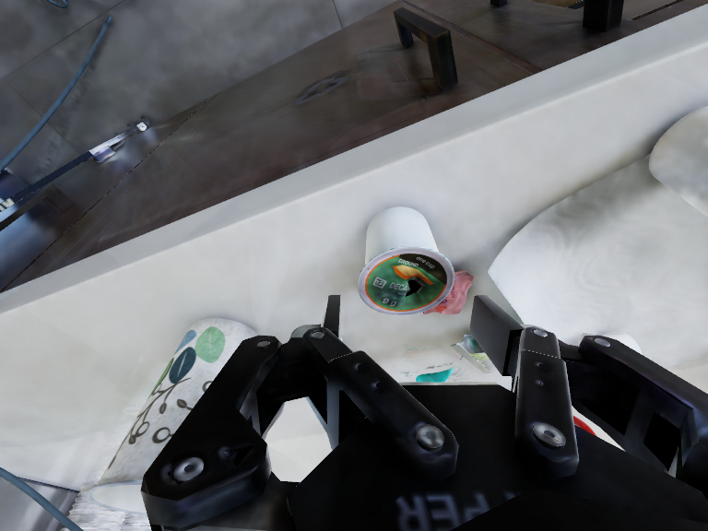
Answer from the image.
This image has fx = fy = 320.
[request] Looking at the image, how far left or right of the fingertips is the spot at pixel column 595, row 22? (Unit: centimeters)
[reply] Right: 13.6 cm.
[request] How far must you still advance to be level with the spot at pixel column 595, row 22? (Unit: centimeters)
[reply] 9.3 cm.
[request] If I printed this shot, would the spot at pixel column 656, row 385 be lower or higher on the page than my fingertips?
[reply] Lower.
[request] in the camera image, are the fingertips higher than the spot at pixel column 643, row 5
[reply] No.
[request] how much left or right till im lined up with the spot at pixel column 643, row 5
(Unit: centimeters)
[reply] Right: 17.9 cm.
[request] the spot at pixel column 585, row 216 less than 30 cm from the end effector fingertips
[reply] Yes.
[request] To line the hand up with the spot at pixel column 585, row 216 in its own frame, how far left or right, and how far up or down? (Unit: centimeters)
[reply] Right: 11.2 cm, up: 4.4 cm.
